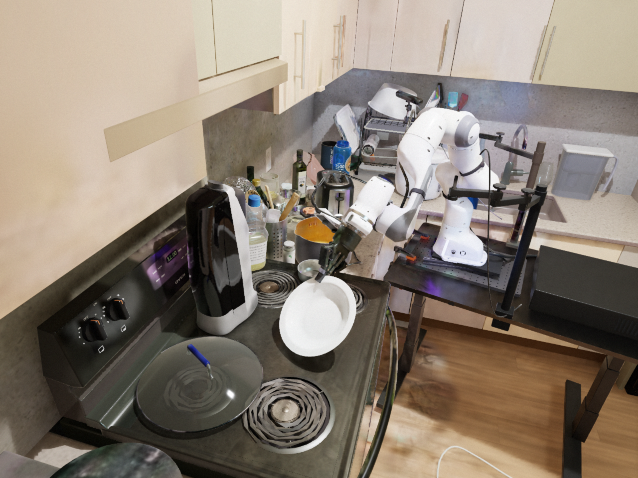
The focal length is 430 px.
Input: Checking: how far is the filter jug seen at (588, 172) from the round glass disc seen at (231, 372)? [centimetres] No need to be exact. Number only.
Output: 216
Input: What's the z-distance of the white dish seen at (318, 321) from the camera? [centimetres] No need to be exact. Number only.
Output: 120
Input: At what distance from the camera does the round glass disc seen at (231, 372) appear? [centimetres] No need to be exact. Number only.
Output: 104
Input: From where the camera stands, is the tall drink appliance seen at (229, 273) or the filter jug seen at (588, 172) closer?
Output: tall drink appliance
Input: depth of point (562, 132)
[centimetres] No need to be exact. Number only.
Output: 239
Input: How far is point (529, 215) from me, looking through this camera? [centimetres] No need to be exact. Number only.
Output: 137
